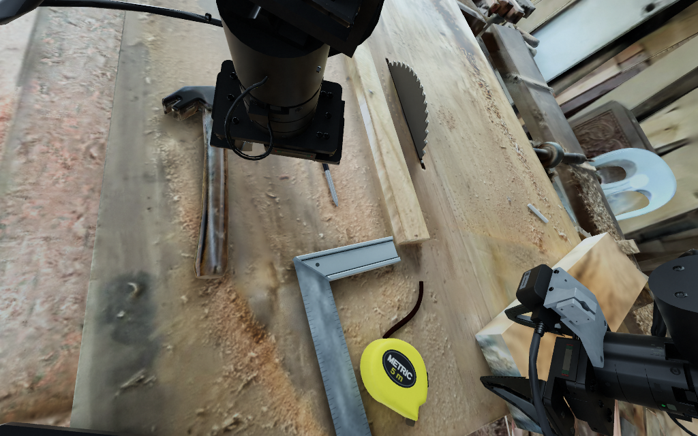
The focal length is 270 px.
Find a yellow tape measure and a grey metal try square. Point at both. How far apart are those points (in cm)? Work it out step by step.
Yellow tape measure: pixel (384, 377), depth ≈ 32.2 cm
Grey metal try square: pixel (323, 325), depth ≈ 34.4 cm
Gap across the image ≈ 9.0 cm
Depth gap = 34.4 - 32.2 = 2.2 cm
Distance = √(gap across the image² + depth gap²) = √(9.0² + 2.2²) = 9.3 cm
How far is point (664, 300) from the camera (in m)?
0.181
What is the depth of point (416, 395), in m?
0.329
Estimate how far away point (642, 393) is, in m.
0.219
